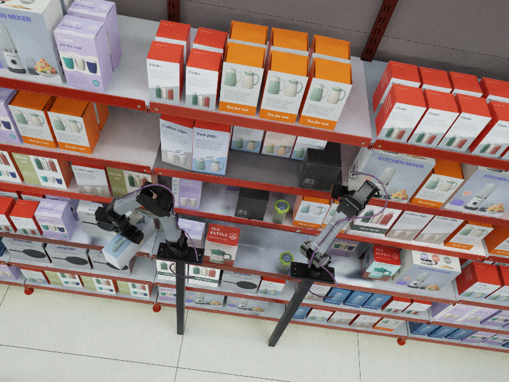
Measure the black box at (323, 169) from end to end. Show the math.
Physical span ~ 18.1 cm
Edges: (300, 166), (339, 172)
Span in the image = sqrt((339 - 300)**2 + (172 - 166)**2) = 39 px
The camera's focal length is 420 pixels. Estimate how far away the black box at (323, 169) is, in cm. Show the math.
Distance from the camera = focal length * physical span / span in the image = 420 * 18.1 / 39 = 194.9 cm
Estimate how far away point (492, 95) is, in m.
1.577
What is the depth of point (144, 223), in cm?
196.7
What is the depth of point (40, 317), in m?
2.753
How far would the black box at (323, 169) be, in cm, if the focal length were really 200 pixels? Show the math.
Distance from the camera = focal length * physical span / span in the image = 200 * 18.1 / 39 = 92.8 cm
